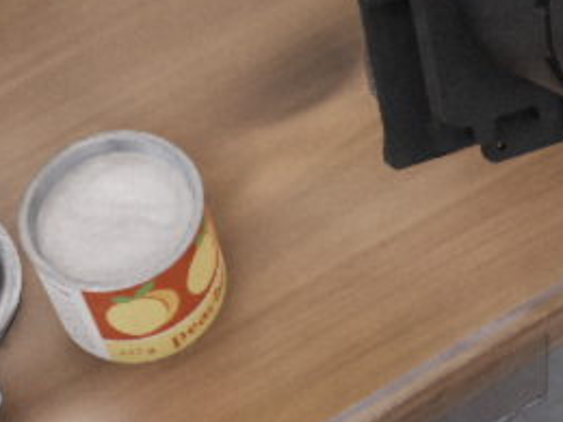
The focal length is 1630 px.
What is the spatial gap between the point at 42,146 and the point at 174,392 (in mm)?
125

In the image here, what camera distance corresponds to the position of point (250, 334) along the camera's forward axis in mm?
583

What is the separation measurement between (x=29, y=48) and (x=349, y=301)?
18.2 cm

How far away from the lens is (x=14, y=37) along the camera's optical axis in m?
0.672

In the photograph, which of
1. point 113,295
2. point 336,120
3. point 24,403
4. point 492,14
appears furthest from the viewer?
point 336,120

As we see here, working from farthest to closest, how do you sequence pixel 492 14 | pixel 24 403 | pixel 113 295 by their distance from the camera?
pixel 24 403, pixel 113 295, pixel 492 14

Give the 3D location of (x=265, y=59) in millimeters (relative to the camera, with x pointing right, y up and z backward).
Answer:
(-6, 60, -649)

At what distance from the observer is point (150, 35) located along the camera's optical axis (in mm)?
663

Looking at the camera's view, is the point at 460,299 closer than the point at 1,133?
Yes

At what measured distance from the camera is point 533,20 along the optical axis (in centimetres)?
39.4

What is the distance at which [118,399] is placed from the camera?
0.576 metres

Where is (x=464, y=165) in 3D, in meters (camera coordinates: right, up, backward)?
(0.068, 0.017, -0.611)

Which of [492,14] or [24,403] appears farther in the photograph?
[24,403]

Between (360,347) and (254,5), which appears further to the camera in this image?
(254,5)

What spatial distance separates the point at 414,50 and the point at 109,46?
0.227 metres

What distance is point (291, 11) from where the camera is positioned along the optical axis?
661mm

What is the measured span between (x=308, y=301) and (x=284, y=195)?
0.154ft

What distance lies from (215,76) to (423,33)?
21.4cm

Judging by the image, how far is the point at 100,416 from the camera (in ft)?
1.880

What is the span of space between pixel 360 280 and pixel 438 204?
0.042 metres

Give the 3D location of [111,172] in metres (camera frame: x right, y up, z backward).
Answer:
(-0.060, 0.014, -0.572)

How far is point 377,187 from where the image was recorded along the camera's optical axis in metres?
0.610

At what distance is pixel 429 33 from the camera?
0.439 metres
